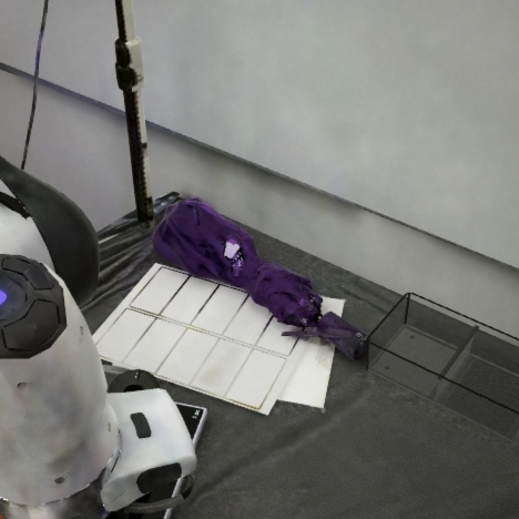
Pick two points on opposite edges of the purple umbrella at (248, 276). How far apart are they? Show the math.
True size ≈ 37.0 cm
Edge pixels: (164, 214), (360, 359)
Size in the image = √((360 - 164)² + (359 - 214)²) = 244 px
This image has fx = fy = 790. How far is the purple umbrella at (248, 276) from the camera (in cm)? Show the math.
Distance from the camera = focal length × true size / size in the image = 790 × 37.0 / 244 = 119.8 cm
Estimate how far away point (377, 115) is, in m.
1.082
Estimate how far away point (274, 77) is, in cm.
115.2
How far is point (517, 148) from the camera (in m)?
0.985
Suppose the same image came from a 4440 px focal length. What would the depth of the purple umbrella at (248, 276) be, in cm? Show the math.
Distance from the camera = focal length × true size / size in the image = 4440 × 37.0 / 244 = 673.3 cm
